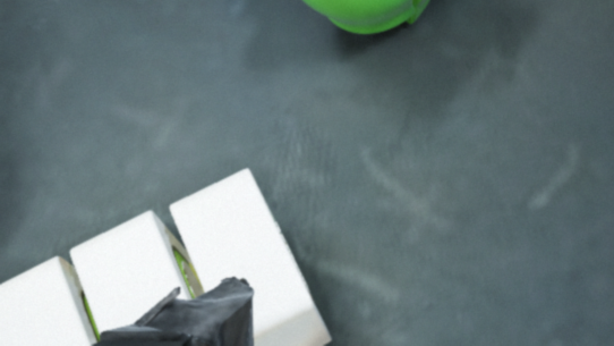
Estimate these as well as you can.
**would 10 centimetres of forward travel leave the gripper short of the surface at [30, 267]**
No.

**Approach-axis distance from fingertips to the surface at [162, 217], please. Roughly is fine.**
8 centimetres.

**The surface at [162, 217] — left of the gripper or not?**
Yes.

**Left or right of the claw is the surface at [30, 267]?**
Left.

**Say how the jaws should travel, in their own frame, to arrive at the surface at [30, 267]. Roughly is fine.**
Left 11 centimetres, down 5 centimetres, forward 7 centimetres.

